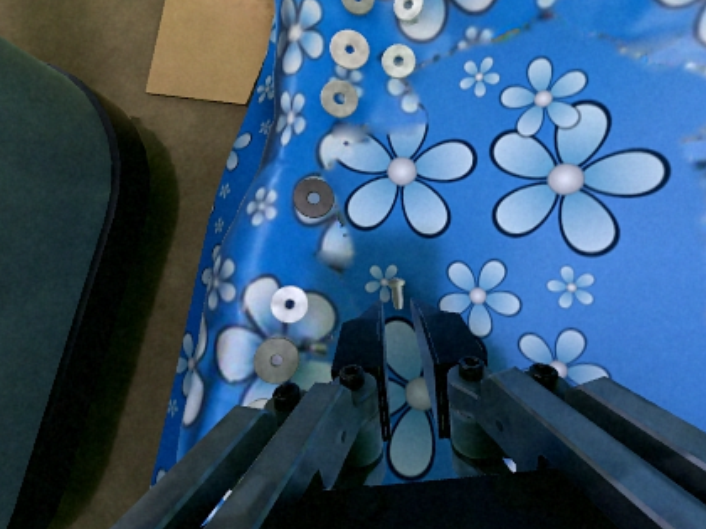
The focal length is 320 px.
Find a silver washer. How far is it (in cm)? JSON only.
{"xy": [348, 62], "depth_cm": 15.5}
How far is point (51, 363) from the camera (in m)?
0.301
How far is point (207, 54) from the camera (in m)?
0.452
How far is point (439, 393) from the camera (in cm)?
7.6
